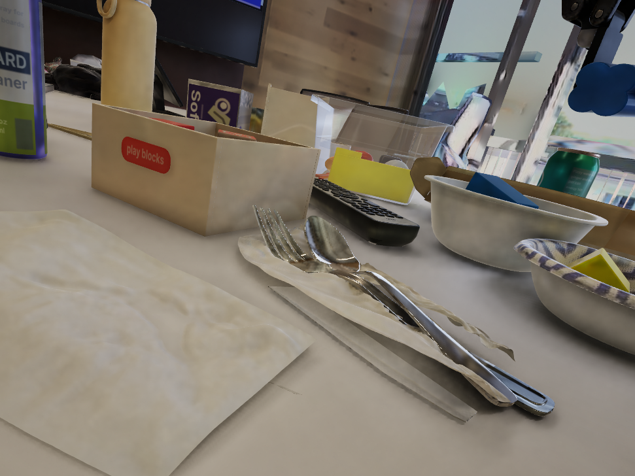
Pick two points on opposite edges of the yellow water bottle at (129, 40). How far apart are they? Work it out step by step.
True span ≈ 9.1 cm
Endpoints: (102, 42), (156, 39)
Span in pixels = √((156 - 102)² + (42 - 39)²) = 54 px
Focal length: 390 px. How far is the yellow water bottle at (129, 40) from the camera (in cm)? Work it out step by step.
Distance from the camera = focal length · true span / span in pixels = 390 · 9.1 / 54 = 65.7 cm
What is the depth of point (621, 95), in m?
0.237
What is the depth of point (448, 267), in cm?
31.9
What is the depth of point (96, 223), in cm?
24.4
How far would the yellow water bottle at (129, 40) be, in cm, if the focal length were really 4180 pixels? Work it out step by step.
Distance from the camera = focal length · true span / span in pixels = 4180 · 9.1 / 54 = 704.4 cm
